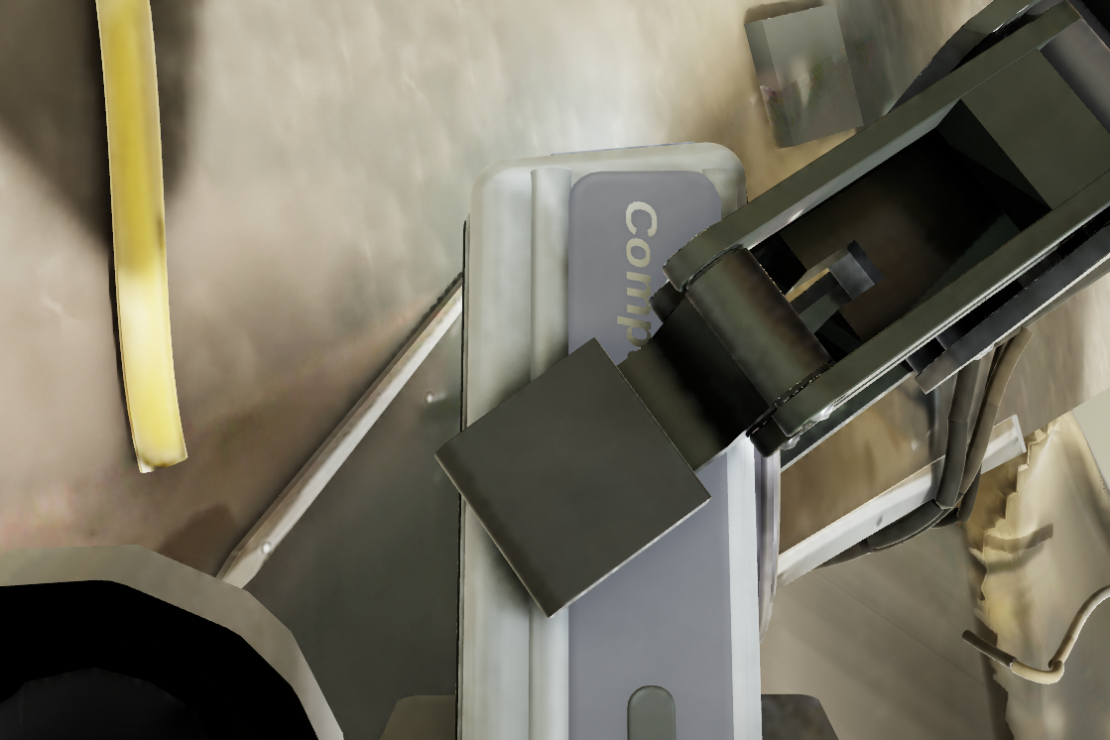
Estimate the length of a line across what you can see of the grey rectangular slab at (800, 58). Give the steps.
Real span ≈ 5.0 cm
Edge pixels: (789, 13), (820, 138)
Apparent span = √((820 - 789)² + (138 - 13)²) = 129 px
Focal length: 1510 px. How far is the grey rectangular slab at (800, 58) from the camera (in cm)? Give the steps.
Depth = focal length · real span / apparent span = 1510 · 5.0 / 129 = 58.5 cm
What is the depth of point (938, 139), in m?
0.144
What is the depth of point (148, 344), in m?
0.302
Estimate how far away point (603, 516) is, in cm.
13.3
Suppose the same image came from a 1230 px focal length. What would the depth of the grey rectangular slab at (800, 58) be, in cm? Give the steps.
Depth = focal length · real span / apparent span = 1230 · 5.0 / 129 = 47.7 cm
